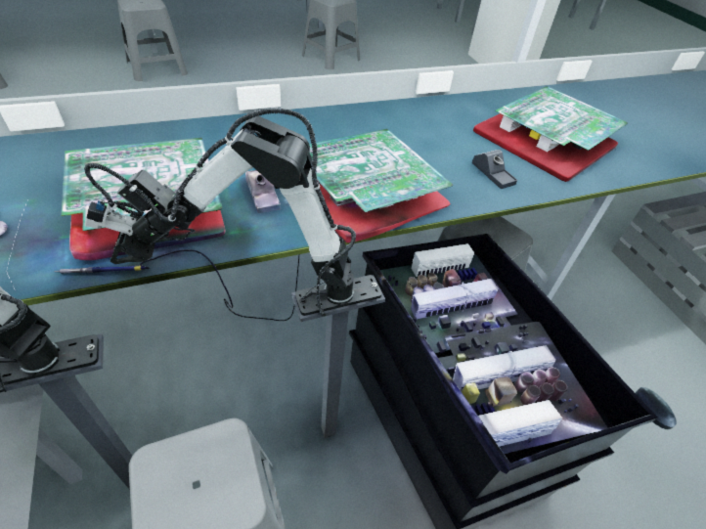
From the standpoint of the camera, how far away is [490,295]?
4.500 feet

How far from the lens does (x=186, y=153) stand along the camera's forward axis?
1.30 metres

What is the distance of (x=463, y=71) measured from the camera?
1829 mm

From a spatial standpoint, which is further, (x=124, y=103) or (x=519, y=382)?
(x=124, y=103)

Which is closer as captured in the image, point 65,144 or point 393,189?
point 393,189

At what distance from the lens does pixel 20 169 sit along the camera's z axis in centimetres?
133.5

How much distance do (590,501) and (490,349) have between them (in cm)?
76.2

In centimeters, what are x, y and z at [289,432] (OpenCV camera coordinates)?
(-22.5, 60.5, 162.7)

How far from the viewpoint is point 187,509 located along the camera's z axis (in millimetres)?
1028

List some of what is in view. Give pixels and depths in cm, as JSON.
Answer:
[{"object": "stool", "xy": [204, 510], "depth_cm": 102.9}, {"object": "black plastic crate", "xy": [391, 354], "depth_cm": 138.7}, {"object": "green circuit board", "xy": [361, 159], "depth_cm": 134.5}]

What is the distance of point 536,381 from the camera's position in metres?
1.16

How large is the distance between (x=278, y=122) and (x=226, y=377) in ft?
3.22

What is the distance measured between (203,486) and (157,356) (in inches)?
34.09

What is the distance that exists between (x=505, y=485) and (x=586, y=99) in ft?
5.40

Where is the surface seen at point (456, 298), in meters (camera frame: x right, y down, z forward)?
(0.304, 0.101, 1.323)

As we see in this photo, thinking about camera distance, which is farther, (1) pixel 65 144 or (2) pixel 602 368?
(1) pixel 65 144

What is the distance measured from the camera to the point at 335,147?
4.522 feet

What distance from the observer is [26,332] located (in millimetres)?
862
